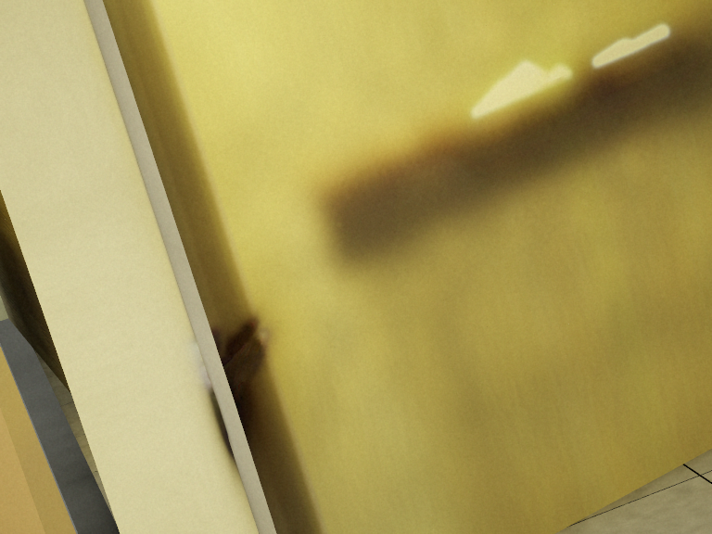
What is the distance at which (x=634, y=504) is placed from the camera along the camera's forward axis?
15.224 ft

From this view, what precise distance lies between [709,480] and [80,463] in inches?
85.07

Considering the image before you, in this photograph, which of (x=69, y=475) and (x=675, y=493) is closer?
(x=675, y=493)

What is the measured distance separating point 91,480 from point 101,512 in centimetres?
29.9

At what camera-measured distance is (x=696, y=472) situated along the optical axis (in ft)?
15.47

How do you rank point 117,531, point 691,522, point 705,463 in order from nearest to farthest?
point 691,522 → point 705,463 → point 117,531

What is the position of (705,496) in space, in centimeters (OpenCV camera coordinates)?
(74.7, 49.1, 457.0)

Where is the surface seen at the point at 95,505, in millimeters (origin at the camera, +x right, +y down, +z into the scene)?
(-697, 640, 5725)

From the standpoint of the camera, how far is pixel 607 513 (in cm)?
464.0

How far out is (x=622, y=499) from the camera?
4690 mm

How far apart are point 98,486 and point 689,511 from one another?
1.96m

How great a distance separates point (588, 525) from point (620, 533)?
0.11m

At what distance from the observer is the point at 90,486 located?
5.90m

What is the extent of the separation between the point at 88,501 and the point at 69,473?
0.31 meters

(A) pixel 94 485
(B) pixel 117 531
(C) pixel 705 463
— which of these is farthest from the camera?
(A) pixel 94 485

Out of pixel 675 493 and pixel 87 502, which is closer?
pixel 675 493

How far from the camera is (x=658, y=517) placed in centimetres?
453.4

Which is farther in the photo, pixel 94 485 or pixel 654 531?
pixel 94 485

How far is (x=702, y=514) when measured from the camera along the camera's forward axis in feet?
14.72

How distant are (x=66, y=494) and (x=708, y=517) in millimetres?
2105

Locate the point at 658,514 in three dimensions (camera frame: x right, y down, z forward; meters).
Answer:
(0.645, 0.529, 4.549)

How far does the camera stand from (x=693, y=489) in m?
4.62

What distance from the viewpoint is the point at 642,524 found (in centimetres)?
452.8
